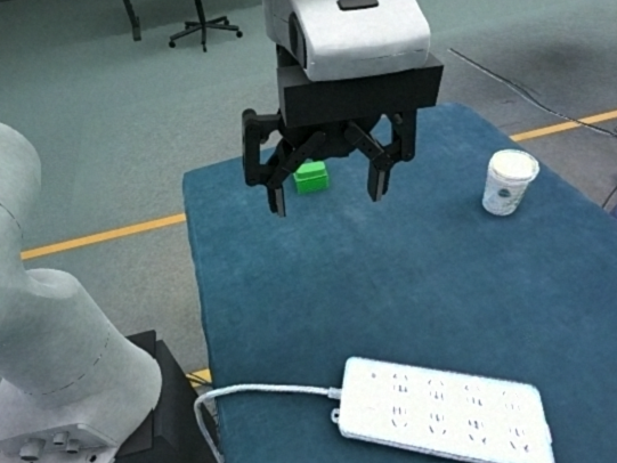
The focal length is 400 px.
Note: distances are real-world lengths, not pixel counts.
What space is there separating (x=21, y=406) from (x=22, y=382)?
8.2 cm

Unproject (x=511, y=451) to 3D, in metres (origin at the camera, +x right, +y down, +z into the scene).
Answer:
(0.223, 0.241, 0.460)

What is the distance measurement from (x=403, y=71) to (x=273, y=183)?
0.150m

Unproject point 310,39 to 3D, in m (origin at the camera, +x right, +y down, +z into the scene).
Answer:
(0.001, -0.095, 0.192)

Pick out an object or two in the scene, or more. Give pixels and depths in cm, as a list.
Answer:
- white power strip (436,419): 48.7 cm
- green block (313,176): 80.1 cm
- white paper cup (500,194): 70.6 cm

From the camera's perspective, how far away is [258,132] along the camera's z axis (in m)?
0.298

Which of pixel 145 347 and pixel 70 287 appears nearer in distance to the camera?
pixel 70 287

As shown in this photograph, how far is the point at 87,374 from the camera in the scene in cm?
42.9

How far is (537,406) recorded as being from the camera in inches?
19.29

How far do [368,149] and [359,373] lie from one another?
0.322 metres

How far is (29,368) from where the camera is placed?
1.227 ft

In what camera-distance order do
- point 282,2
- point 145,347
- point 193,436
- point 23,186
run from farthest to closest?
point 193,436
point 145,347
point 23,186
point 282,2

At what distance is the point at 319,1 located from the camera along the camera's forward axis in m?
0.204

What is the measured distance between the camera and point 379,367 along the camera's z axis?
1.747 ft

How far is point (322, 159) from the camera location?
33.1 centimetres

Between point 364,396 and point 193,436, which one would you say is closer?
point 364,396

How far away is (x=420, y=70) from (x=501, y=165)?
1.793 ft

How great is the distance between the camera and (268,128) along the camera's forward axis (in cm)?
30.5
